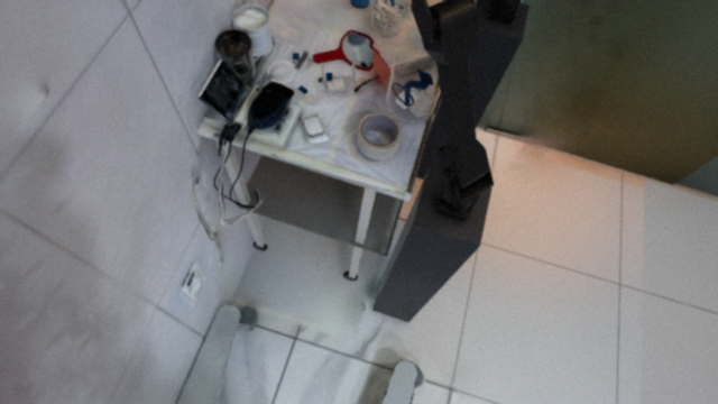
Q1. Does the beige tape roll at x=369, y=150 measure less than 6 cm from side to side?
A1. no

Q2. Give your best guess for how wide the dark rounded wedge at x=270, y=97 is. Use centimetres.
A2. roughly 6.7 cm

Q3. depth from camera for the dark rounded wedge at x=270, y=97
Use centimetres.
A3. roughly 91.2 cm

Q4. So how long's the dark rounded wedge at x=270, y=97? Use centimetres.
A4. roughly 12.3 cm

